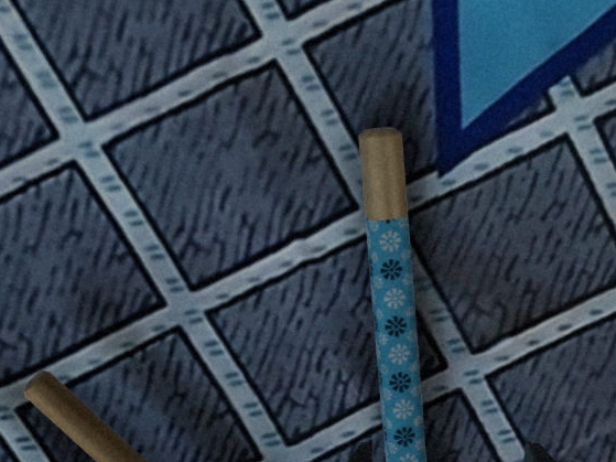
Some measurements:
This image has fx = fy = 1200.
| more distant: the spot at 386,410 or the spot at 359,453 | spot at 386,410 |
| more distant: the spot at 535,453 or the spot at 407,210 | spot at 407,210 |
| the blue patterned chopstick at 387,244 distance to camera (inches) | 9.2 |
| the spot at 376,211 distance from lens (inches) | 9.1 |
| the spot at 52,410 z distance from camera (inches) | 9.3 |
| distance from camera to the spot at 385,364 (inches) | 9.4 |
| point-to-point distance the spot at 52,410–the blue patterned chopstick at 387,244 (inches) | 2.8 |
